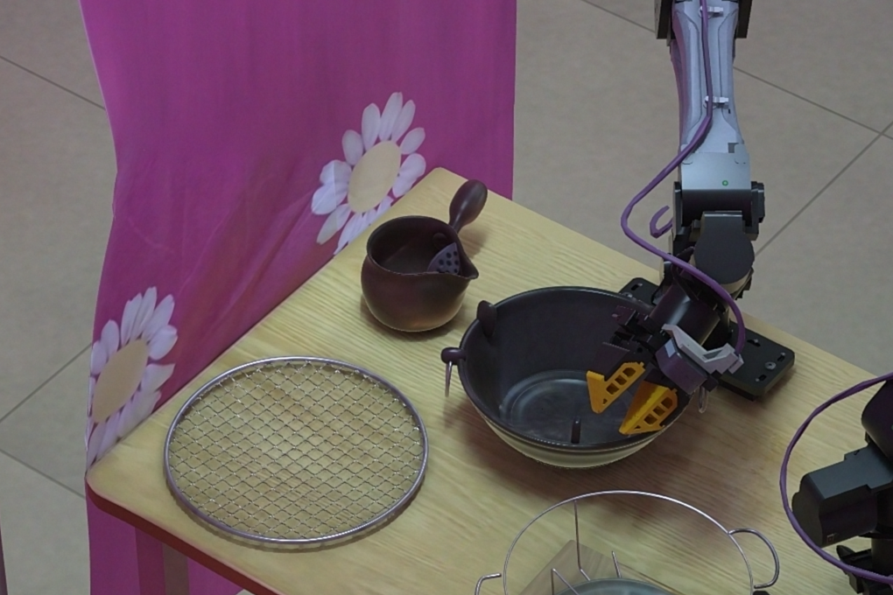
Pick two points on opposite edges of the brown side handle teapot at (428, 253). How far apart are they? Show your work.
Physical size: about 10.7 cm
Edge pixels: (366, 247), (469, 258)
Size in pixels = sqrt((469 - 366)^2 + (258 - 247)^2) = 104 px
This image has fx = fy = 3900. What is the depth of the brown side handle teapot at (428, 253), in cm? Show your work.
Distance = focal length * physical size / size in pixels = 3900 * 10.7 / 104 = 401.2 cm
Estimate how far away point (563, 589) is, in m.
3.725
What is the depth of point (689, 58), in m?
3.797
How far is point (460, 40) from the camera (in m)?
4.143
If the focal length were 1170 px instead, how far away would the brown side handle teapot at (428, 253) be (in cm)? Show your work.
Distance = focal length * physical size / size in pixels = 1170 * 10.7 / 104 = 120.4 cm
